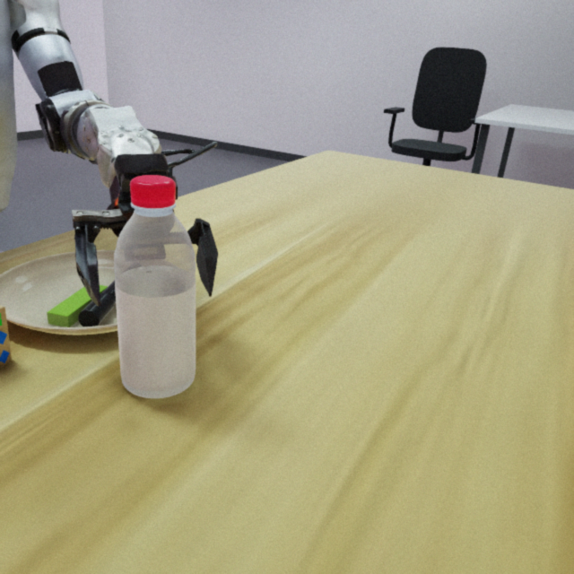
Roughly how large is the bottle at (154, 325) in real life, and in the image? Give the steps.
True span: about 14.8 cm
Edge pixels: (154, 208), (154, 397)
Span in pixels = 397 - 208 = 189 px
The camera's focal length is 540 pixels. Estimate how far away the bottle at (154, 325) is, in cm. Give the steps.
Depth = focal length * true span / span in pixels = 540 * 14.8 / 189 = 42.3 cm
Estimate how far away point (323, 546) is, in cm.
30.9
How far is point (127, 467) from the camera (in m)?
0.35
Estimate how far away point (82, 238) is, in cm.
43.4
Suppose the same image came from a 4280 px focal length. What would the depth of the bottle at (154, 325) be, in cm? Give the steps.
Depth = focal length * true span / span in pixels = 4280 * 14.8 / 189 = 335.2 cm
